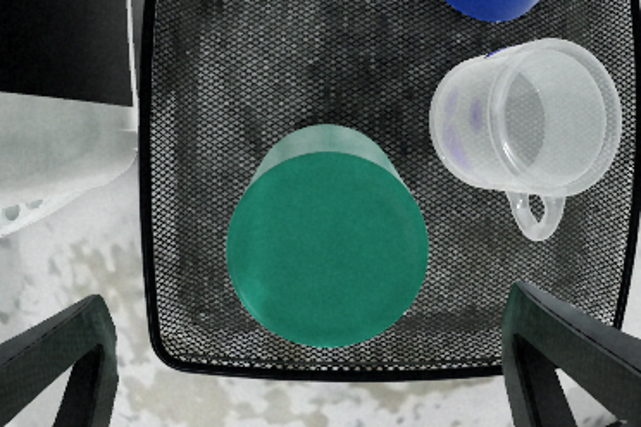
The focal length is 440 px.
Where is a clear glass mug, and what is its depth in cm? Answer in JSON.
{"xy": [567, 114], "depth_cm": 14.9}
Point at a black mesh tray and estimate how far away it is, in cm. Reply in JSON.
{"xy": [307, 26], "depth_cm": 22.4}
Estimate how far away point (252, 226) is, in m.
0.119
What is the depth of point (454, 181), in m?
0.231
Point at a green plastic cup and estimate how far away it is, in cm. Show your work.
Pixel: (316, 245)
Edge pixels: (238, 296), (406, 187)
Apparent size = sqrt((406 - 238)^2 + (296 - 187)^2) = 200 px
Real size ≈ 5.6 cm
Depth = focal length * real size / apparent size = 440 * 5.6 / 200 = 12.3 cm
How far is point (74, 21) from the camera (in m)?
0.164
